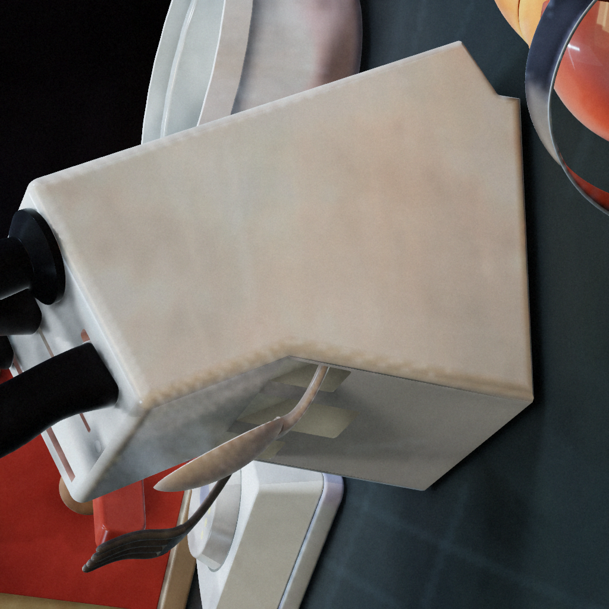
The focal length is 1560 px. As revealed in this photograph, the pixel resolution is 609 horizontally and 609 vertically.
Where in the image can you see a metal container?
(557, 31)

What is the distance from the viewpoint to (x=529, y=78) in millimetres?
257

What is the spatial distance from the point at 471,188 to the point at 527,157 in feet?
0.086

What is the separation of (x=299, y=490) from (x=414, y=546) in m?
0.070

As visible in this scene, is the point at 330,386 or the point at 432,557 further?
the point at 432,557

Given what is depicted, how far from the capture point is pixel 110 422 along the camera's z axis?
372 millimetres

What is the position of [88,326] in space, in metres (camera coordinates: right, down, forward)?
(-0.051, 0.005, 0.365)

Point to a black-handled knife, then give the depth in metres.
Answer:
(87, 374), 0.359 metres

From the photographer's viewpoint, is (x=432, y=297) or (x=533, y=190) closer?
(x=432, y=297)

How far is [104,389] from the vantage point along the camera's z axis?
14.12 inches

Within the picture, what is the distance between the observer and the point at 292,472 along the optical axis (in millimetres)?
522

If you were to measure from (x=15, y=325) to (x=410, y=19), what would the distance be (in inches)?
8.73

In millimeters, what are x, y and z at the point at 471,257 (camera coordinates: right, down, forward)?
(43, -12, 404)

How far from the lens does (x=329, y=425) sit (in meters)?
0.421

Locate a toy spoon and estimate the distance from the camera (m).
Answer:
(225, 453), 0.359 m

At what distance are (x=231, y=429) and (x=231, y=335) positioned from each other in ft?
0.176

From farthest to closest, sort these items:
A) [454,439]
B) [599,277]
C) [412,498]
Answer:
[412,498]
[454,439]
[599,277]

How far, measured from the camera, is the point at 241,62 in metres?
0.562

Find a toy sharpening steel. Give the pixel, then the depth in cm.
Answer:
[39, 256], 36.5 cm

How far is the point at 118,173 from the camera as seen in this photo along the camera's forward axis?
379 millimetres

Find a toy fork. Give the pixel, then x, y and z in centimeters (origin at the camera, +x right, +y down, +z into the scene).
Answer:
(123, 549), at (-4.6, 6.2, 39.5)

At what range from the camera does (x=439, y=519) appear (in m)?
0.442
